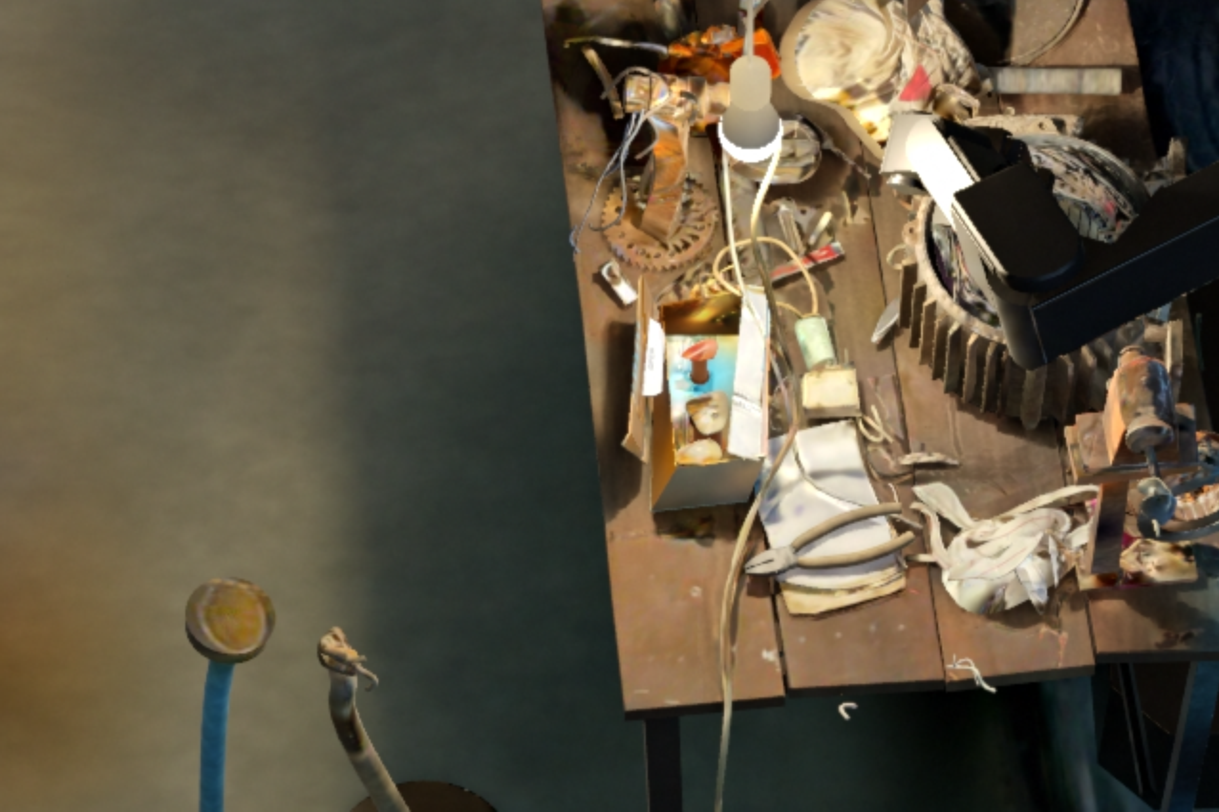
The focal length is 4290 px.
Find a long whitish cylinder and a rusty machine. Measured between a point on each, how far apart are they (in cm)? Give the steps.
Long whitish cylinder: at (1021, 75), depth ≈ 458.9 cm
Rusty machine: at (1135, 417), depth ≈ 397.3 cm
Gap across the image ≈ 35.0 cm
Depth gap = 458.9 - 397.3 = 61.6 cm
Straight-line distance = sqrt(gap across the image^2 + depth gap^2) = sqrt(35.0^2 + 61.6^2) = 70.8 cm
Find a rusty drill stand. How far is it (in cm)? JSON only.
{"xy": [673, 106], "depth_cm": 430.3}
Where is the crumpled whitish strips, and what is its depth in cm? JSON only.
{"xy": [988, 570], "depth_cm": 427.2}
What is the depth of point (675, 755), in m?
4.412
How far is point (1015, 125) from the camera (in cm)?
441.0
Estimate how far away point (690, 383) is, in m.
4.431
